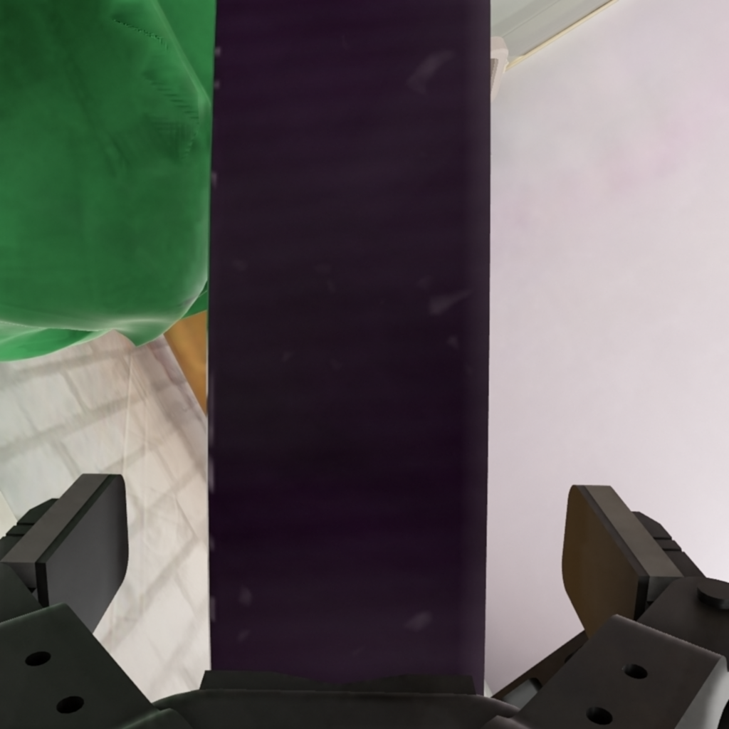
the point at 107,178 horizontal side vs hand: left
the point at 90,17 horizontal side vs hand: left
the point at 140,294 horizontal side vs hand: left
